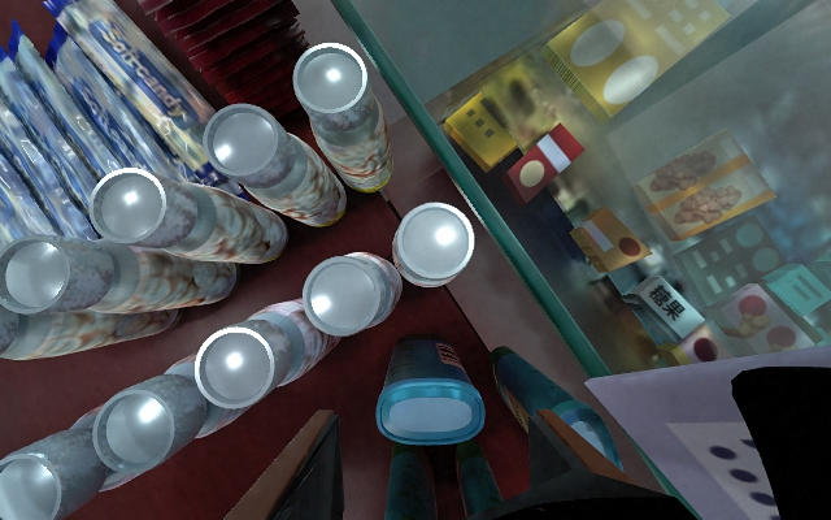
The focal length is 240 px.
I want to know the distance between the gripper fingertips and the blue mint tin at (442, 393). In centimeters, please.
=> 2.5 cm.
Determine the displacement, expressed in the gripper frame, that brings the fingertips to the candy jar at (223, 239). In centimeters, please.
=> The candy jar at (223, 239) is 9.5 cm left, 6.7 cm up and 4.2 cm forward.
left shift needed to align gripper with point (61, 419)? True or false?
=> true
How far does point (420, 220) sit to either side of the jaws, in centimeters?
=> 0.4 cm left or so.
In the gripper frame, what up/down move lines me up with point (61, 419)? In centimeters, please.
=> For the arm to point straight at point (61, 419), its up/down shift in the gripper's frame is 4.5 cm down.
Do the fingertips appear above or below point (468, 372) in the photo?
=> In the photo, the fingertips are below point (468, 372).
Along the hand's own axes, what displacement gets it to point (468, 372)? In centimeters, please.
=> In the end effector's own frame, reaching point (468, 372) takes a move of 3.1 cm right, 1.5 cm down and 10.0 cm forward.
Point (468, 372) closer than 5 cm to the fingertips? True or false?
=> false
